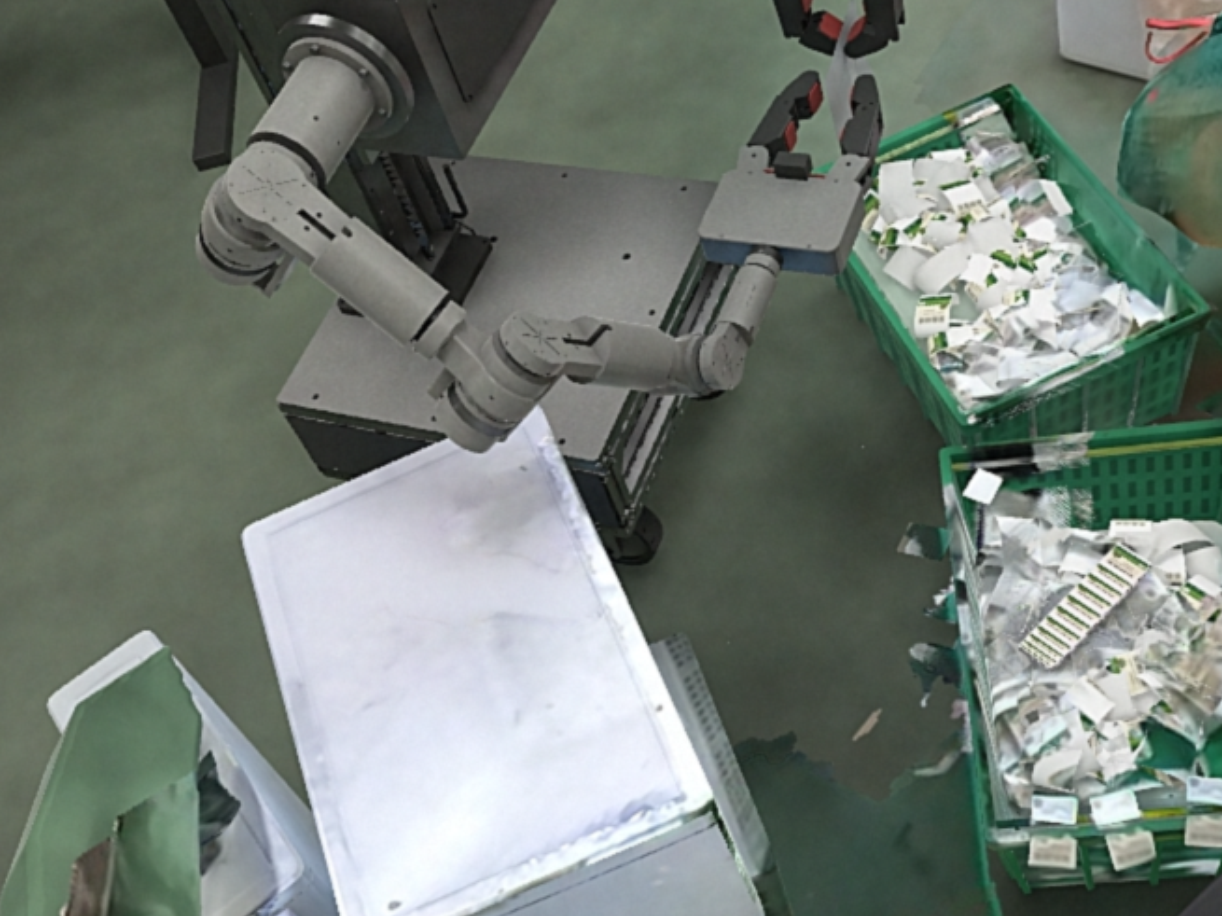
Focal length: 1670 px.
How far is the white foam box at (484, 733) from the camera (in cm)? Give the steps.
True size ~ 38.5 cm
Edge pixels: (312, 809), (652, 660)
Size in pixels = sqrt((652 - 312)**2 + (809 - 660)**2) = 371 px
Distance from the camera = focal length * true size / size in pixels = 1670 * 38.5 / 371 = 173.3 cm
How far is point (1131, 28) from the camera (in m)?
2.863
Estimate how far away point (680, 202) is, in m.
2.440
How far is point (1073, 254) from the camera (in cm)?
245.9
